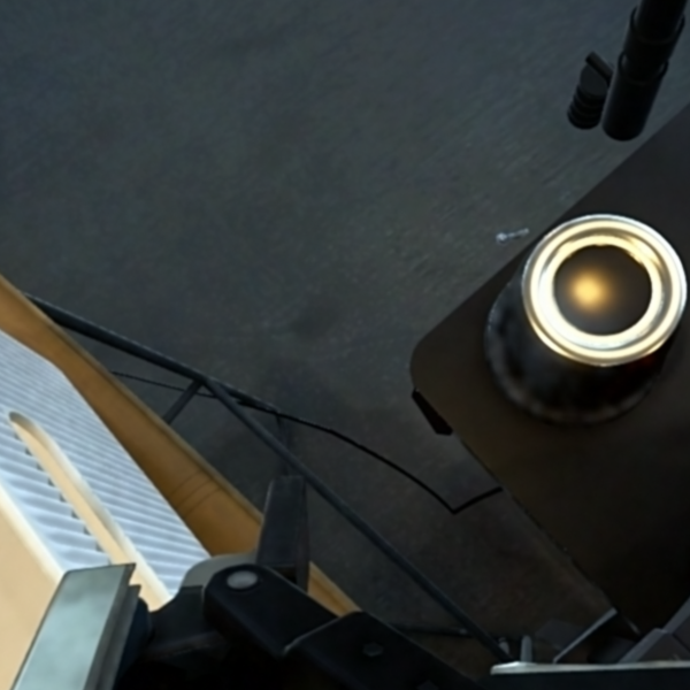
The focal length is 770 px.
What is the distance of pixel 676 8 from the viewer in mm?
284

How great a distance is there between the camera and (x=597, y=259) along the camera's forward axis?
27.3 centimetres

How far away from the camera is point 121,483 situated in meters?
0.297

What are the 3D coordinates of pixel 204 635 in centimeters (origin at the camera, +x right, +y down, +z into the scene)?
(-2.0, 4.2, 10.8)

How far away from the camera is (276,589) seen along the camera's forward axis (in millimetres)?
109

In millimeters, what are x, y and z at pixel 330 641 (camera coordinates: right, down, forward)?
(-2, 36, 90)

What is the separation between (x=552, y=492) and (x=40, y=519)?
20.7 centimetres

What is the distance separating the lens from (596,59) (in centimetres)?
35.3

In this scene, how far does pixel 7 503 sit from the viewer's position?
7.49 inches

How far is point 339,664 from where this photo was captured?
8.6cm

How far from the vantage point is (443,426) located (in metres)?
0.338

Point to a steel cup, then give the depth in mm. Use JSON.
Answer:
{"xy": [588, 342], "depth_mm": 264}
